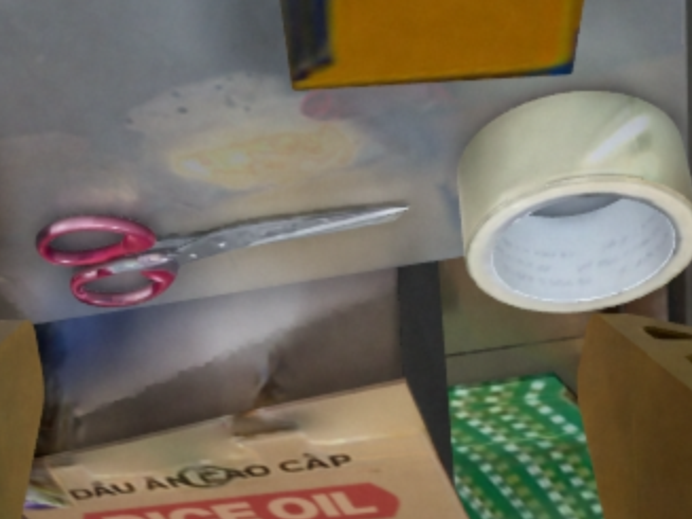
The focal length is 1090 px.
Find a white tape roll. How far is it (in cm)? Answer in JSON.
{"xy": [589, 267], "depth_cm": 49.9}
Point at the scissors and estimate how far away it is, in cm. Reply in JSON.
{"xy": [140, 255], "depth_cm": 54.5}
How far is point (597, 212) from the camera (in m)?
0.512
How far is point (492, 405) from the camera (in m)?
1.080
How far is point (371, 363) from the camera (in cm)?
54.6
